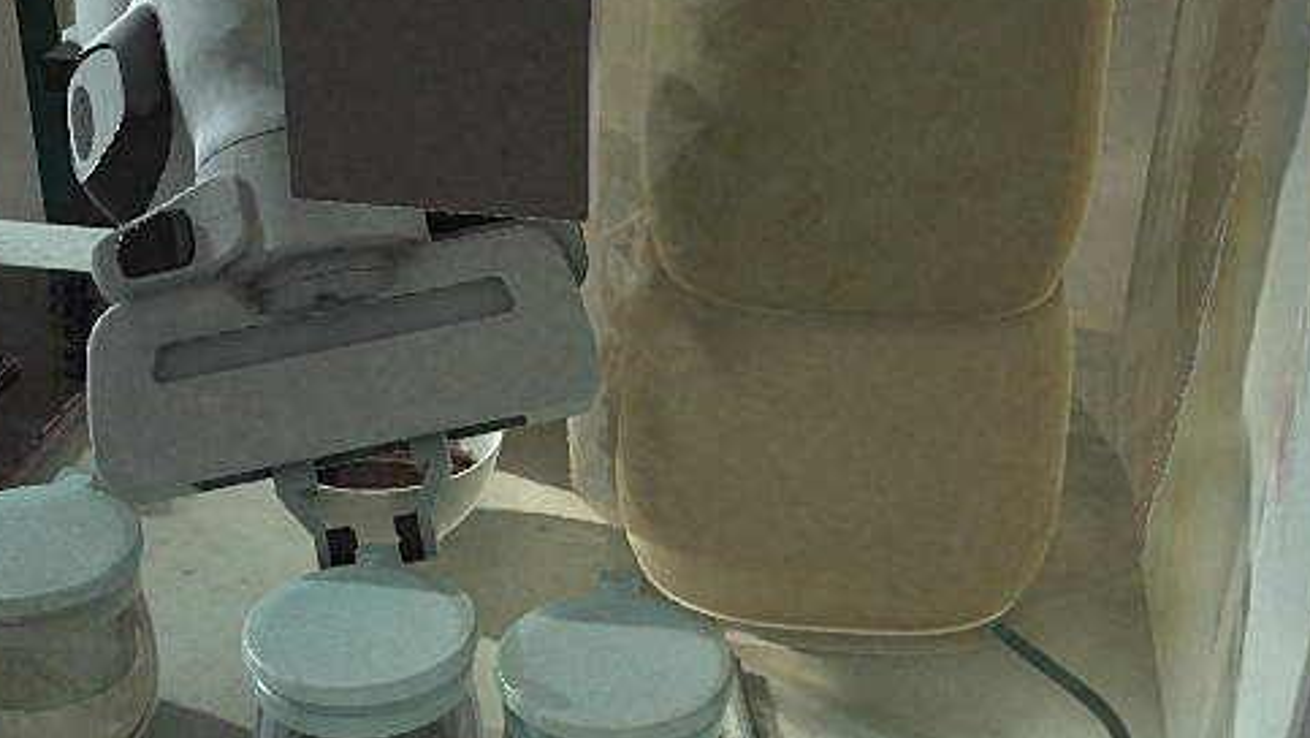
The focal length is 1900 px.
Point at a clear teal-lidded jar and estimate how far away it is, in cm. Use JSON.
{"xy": [408, 647], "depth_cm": 67.6}
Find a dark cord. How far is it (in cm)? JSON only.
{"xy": [747, 714], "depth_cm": 79.2}
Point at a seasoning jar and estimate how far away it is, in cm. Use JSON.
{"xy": [23, 595], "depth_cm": 70.5}
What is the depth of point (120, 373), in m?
0.735
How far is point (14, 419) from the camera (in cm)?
99.5
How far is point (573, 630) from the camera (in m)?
0.690
